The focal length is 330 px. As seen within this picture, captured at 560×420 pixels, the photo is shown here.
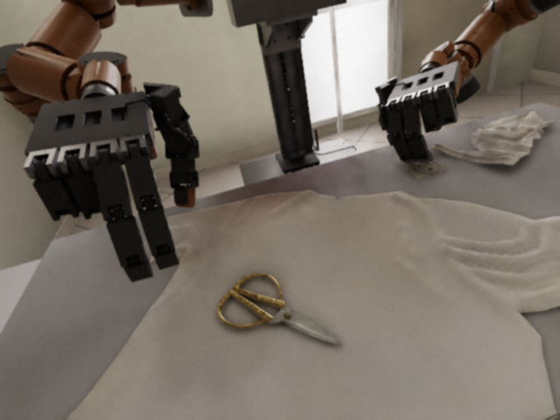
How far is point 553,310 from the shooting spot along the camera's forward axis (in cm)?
39.7

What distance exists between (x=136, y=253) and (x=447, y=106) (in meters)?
0.570

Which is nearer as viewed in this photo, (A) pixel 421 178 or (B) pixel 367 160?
(A) pixel 421 178

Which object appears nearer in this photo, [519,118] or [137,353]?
[137,353]

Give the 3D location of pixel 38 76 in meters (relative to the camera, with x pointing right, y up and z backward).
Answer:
(-0.426, 0.235, -0.584)

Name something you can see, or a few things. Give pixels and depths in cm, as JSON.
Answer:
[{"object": "gold handled scissors", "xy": [295, 324], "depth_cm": 43.3}]

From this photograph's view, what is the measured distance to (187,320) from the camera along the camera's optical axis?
47.8cm

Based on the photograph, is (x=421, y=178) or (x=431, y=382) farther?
(x=421, y=178)

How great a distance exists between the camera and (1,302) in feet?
3.595

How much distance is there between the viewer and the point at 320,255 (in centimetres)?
53.8

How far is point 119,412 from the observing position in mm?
385

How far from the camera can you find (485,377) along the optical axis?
0.346 metres

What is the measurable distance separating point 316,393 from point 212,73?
229.3cm

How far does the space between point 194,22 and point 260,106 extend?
0.686 m

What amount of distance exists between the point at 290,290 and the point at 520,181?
47.6 centimetres

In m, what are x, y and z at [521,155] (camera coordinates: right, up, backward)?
(0.466, 0.105, -0.639)

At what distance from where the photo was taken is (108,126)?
0.379 meters

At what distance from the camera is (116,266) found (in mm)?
618
